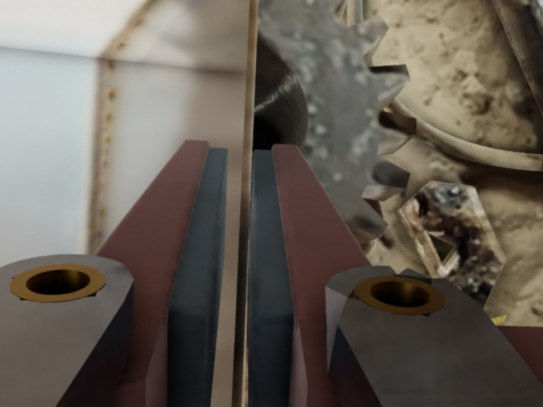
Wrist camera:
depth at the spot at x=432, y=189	0.356 m
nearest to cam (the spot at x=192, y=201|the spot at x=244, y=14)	The spot at x=192, y=201
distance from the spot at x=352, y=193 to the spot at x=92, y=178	0.082 m
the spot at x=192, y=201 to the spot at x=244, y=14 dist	0.063 m
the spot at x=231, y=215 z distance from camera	0.151 m
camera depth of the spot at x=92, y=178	0.150 m
